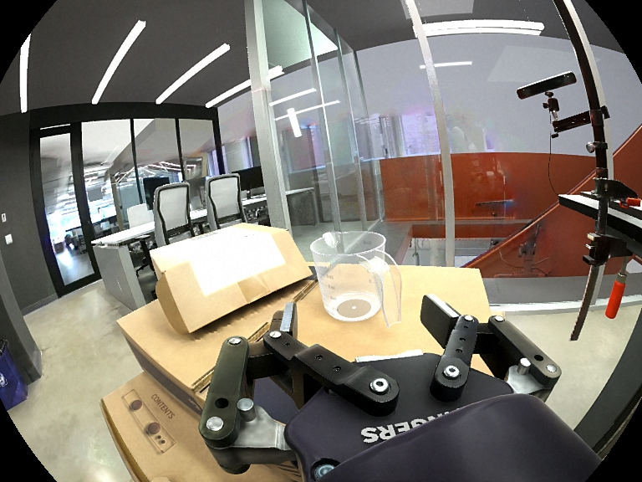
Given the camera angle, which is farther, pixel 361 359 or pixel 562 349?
pixel 562 349

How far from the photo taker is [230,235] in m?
0.380

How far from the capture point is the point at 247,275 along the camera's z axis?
0.310 metres

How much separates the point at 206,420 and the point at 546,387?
126mm

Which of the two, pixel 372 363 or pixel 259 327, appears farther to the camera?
pixel 259 327

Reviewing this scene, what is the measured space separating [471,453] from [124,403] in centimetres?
45.6

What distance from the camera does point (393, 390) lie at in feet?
0.205

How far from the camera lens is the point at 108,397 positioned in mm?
241

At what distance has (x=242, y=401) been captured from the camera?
0.216ft

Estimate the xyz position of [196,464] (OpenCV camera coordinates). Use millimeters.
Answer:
(-143, 256, 174)

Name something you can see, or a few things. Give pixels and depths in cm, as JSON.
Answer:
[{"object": "clear plastic measuring cup", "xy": [369, 275], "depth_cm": 23.6}, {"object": "small brown cardboard box", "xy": [202, 289], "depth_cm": 27.0}]

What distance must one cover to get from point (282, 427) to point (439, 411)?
0.051m

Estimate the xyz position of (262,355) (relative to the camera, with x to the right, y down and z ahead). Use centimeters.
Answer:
(-2.6, 5.1, 10.0)

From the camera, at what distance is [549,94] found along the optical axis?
1.074ft

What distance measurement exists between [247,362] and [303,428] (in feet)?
0.158

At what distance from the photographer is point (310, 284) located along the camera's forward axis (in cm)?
37.3

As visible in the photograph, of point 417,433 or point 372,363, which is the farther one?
point 372,363

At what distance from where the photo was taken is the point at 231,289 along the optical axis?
11.41 inches
